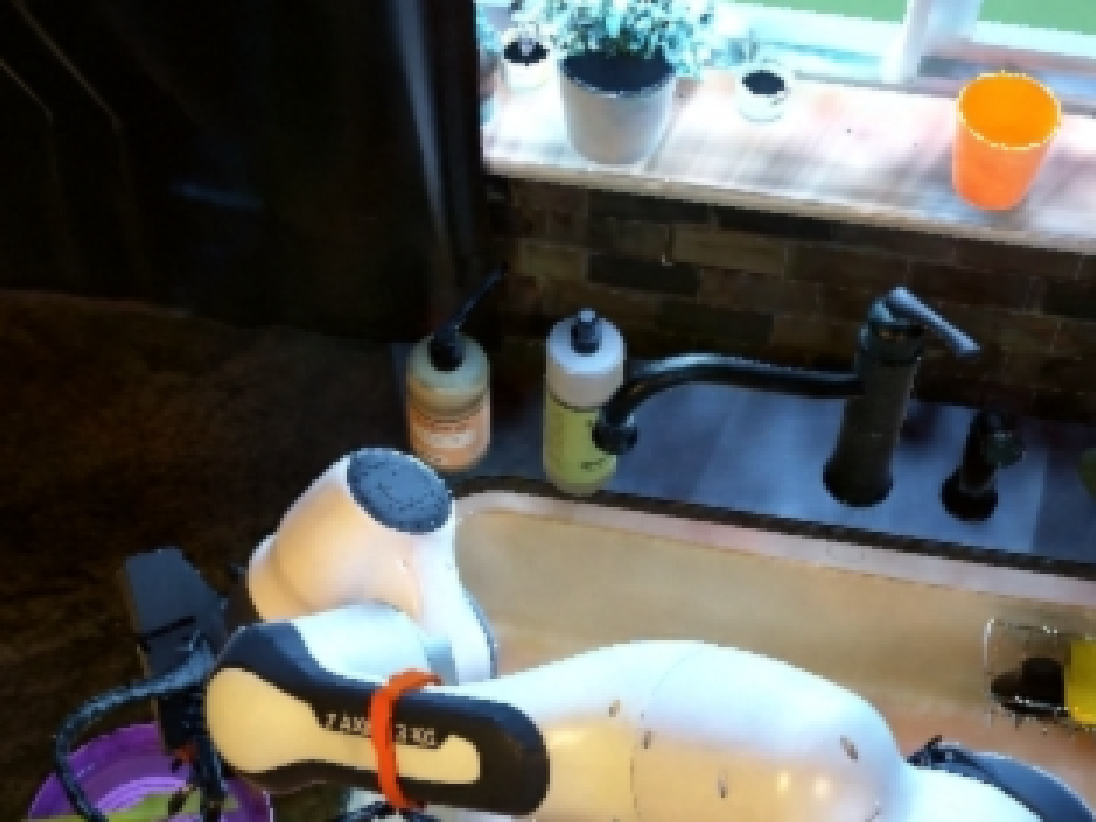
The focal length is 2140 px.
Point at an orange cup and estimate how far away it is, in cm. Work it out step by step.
Position in the image: (1024, 134)
Opposite edges: (1006, 73), (1006, 209)
Span in pixels = 209 - 73 = 136 px
Actual span: about 10.2 cm
Distance = focal length * actual span / span in pixels = 2140 * 10.2 / 136 = 160.5 cm
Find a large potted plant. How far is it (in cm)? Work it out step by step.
Position in the image: (646, 57)
Opposite edges: (557, 73), (714, 4)
Span in pixels = sqrt((714 - 557)^2 + (73 - 4)^2) = 171 px
Actual span: about 12.6 cm
Distance = focal length * actual span / span in pixels = 2140 * 12.6 / 171 = 157.7 cm
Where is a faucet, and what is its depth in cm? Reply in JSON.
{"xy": [849, 473], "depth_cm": 176.4}
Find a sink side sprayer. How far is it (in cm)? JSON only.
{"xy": [982, 459], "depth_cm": 172.9}
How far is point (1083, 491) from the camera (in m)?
1.803
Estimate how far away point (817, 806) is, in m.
1.025
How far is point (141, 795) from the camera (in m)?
1.624
